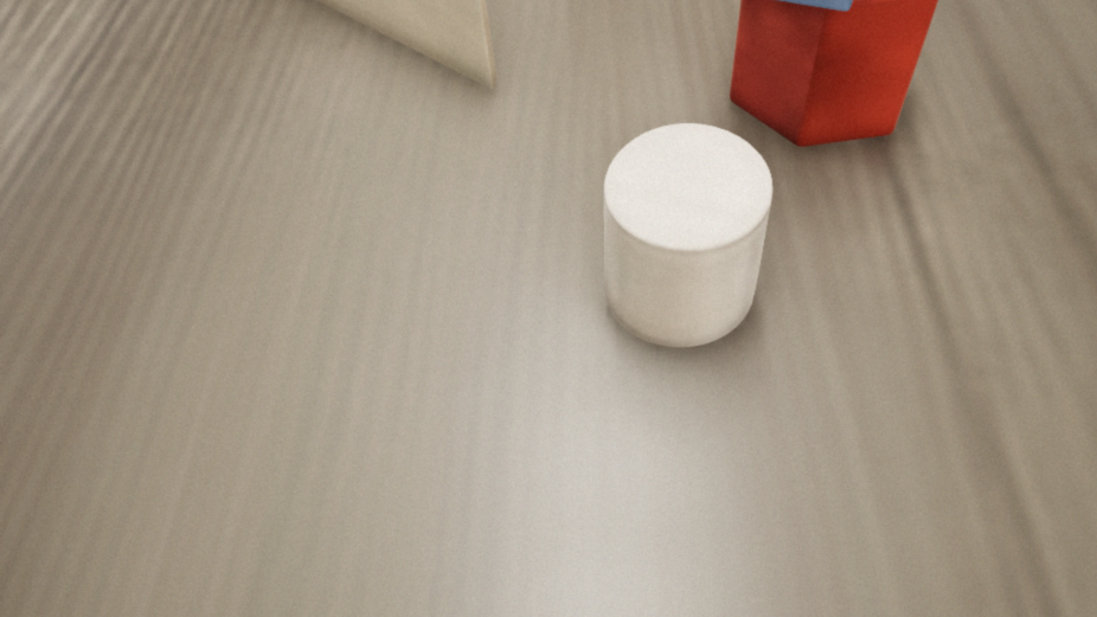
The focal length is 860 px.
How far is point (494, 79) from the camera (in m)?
0.21
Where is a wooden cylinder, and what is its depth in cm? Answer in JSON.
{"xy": [688, 268], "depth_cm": 14.0}
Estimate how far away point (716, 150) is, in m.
0.15
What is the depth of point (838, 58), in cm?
17.4
